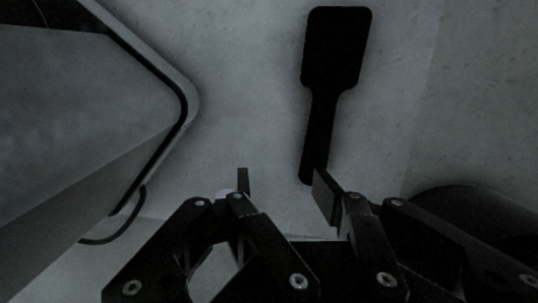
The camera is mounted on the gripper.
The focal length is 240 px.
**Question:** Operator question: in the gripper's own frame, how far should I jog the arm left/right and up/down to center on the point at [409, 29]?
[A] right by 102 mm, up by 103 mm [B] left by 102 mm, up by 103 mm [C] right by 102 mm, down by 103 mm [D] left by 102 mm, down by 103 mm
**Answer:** A

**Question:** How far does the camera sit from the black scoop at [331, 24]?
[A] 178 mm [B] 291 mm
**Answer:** A

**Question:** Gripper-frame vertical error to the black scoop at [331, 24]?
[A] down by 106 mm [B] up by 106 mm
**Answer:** B

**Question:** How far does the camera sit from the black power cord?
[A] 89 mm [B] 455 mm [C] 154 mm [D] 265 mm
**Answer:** D

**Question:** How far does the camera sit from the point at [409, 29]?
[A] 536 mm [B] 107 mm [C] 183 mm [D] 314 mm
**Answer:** C

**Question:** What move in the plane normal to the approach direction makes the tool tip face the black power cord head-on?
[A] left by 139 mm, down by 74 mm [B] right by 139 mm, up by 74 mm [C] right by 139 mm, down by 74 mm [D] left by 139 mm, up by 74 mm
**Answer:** A

